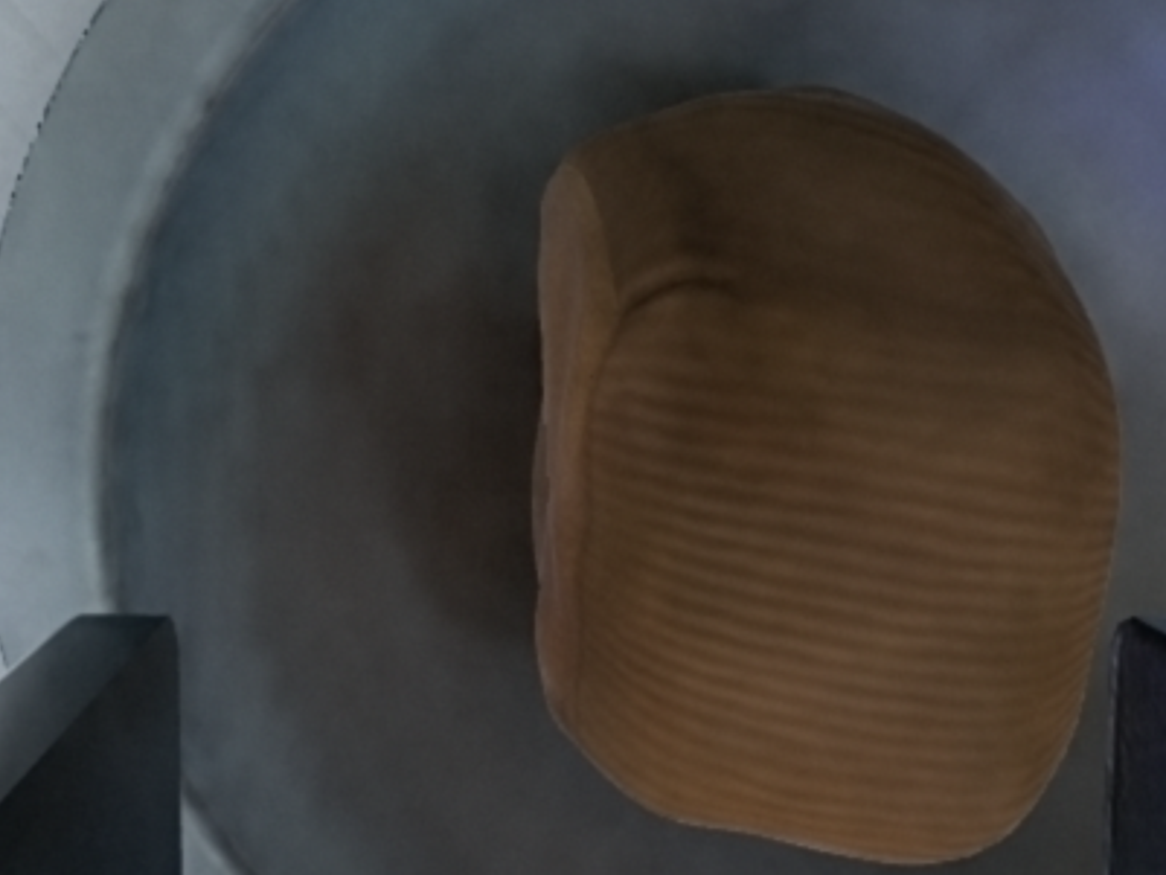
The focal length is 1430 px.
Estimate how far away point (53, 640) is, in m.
0.09
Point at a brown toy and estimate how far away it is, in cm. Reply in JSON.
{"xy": [917, 385], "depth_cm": 13.0}
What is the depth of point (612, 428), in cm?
12.9
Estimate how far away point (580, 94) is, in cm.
17.9
